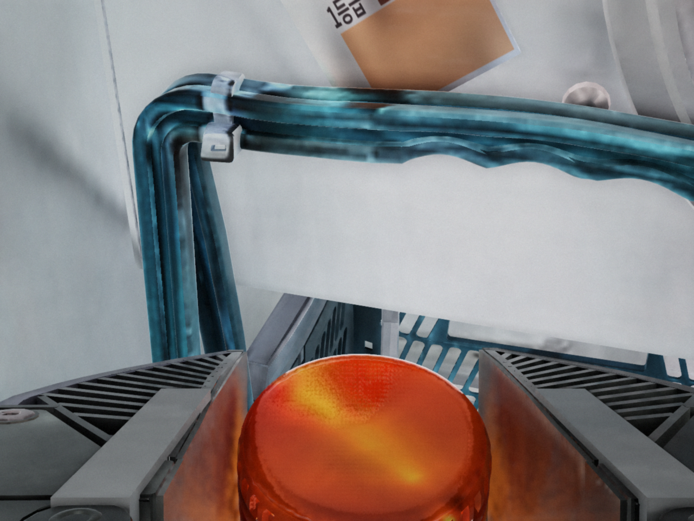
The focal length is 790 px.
| sensor-to-surface at 251,128 distance | 6.8 inches |
| camera depth of the surface at 454,42 | 6.9 inches |
| the surface at 149,213 depth beyond the surface at 11,440 | 4.2 inches |
| real distance the surface at 616,432 to the surface at 481,97 | 4.0 inches |
| the surface at 185,517 range from camera | 3.0 inches |
| the surface at 616,432 depth | 3.0 inches |
| real distance the surface at 185,517 to the surface at 11,440 | 0.8 inches |
